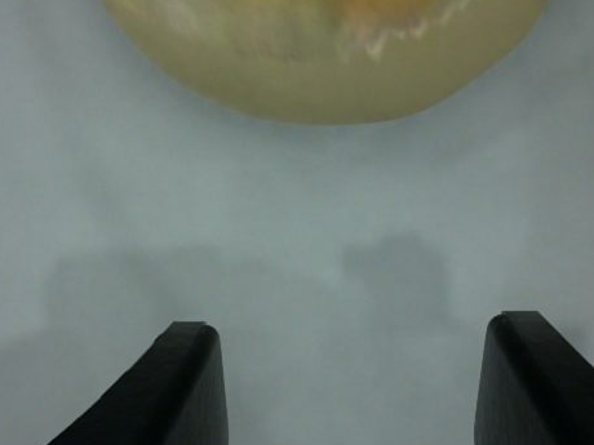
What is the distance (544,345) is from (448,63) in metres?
0.046

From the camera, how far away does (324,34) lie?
95 millimetres

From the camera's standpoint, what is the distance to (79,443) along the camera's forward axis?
0.061 m

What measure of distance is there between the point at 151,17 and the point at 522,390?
0.228 ft

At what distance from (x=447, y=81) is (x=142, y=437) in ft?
0.230

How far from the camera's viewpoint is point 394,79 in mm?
101

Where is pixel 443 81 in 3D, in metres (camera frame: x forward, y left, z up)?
(0.105, -0.022, 0.021)

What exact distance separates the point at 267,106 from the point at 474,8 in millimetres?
33

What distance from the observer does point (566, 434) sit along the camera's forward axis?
0.059 metres

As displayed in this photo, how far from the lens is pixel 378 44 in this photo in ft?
0.317

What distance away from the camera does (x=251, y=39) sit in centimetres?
9.6

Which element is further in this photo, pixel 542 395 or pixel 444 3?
pixel 444 3

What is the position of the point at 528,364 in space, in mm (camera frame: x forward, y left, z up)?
(70, -24, -15)

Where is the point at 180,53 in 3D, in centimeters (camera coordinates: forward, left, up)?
(10.1, 1.7, 2.4)

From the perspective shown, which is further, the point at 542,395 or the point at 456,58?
the point at 456,58

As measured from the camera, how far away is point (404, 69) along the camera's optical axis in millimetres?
100

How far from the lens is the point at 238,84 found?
0.102m

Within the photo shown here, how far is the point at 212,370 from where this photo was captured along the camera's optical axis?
0.267ft

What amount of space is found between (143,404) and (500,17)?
7.2cm
